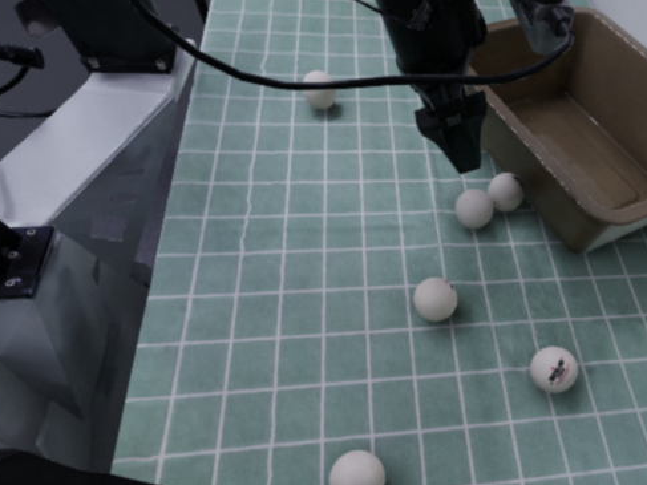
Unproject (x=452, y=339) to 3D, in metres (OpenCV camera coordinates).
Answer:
(0.126, 0.092, 0.359)

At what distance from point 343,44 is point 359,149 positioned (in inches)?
8.46

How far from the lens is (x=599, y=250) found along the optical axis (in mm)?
393

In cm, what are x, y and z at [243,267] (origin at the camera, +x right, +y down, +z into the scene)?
(-5.9, 3.4, 44.9)

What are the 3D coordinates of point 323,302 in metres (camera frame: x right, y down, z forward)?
(0.013, 0.063, 0.409)

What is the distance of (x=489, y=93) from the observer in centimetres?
42.7

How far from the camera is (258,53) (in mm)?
675

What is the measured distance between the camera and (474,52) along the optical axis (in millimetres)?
505

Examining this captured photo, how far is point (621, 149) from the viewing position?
47.8 centimetres

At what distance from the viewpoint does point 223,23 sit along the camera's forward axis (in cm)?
72.8

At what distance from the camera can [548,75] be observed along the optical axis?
0.544 metres

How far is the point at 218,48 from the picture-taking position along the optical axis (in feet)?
2.260

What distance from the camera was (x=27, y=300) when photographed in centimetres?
45.2
